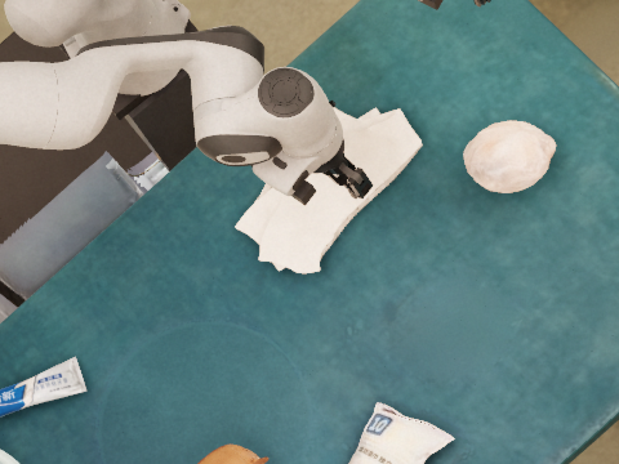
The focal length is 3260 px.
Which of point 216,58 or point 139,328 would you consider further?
point 139,328

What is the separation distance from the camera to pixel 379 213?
15.101ft

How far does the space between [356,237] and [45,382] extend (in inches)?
19.04

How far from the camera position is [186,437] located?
4.556m

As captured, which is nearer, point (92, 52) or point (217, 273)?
point (92, 52)

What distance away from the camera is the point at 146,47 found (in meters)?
4.214

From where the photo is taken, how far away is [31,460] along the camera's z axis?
15.063 ft

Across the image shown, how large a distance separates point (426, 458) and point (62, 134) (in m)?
0.720

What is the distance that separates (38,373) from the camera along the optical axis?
4.630 m

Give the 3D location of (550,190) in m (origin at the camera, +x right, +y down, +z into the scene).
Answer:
(0.337, -0.059, 4.563)

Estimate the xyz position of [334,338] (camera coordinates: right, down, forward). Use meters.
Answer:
(0.035, 0.149, 4.558)

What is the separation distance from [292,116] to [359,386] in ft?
1.695

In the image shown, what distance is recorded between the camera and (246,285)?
181.44 inches

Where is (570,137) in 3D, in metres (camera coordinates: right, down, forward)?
(0.368, -0.133, 4.581)

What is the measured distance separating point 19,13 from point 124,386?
1.881 ft

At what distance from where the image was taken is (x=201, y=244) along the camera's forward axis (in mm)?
4642

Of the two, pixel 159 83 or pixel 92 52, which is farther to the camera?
pixel 159 83

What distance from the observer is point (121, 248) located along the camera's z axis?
4.664 m

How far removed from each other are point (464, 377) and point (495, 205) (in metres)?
0.252

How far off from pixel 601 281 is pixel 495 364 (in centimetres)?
18.6

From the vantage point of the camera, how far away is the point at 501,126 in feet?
14.856
